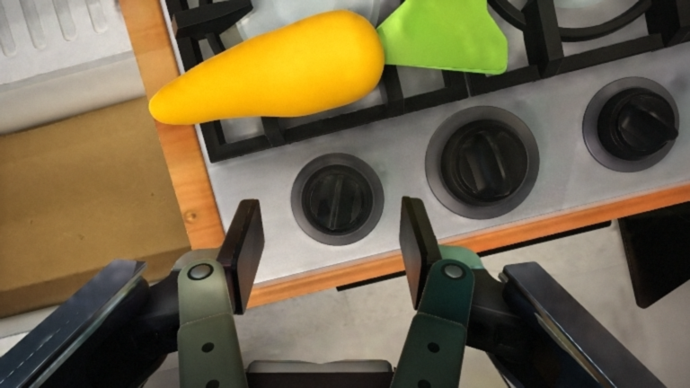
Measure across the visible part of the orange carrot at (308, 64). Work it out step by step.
True size ≈ 14.7 cm
Edges: (151, 98), (496, 25)
Apparent size = sqrt((496 - 151)^2 + (98 - 25)^2) = 353 px
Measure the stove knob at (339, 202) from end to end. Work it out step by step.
True size ≈ 3.8 cm
Edges: (311, 174), (362, 225)
Apparent size = sqrt((362 - 311)^2 + (225 - 174)^2) = 72 px
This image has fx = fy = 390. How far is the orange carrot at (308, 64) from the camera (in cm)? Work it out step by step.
Depth = focal length * true size / apparent size = 390 * 14.7 / 353 = 16.2 cm
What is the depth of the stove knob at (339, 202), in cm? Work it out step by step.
Depth = focal length * true size / apparent size = 390 * 3.8 / 72 = 20.6 cm
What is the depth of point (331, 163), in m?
0.21
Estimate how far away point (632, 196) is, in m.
0.22
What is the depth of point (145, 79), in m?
0.22
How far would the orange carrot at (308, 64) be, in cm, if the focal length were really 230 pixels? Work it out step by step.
Depth = focal length * true size / apparent size = 230 * 14.7 / 353 = 9.6 cm
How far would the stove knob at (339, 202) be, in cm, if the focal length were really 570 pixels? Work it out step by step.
Depth = focal length * true size / apparent size = 570 * 3.8 / 72 = 30.1 cm
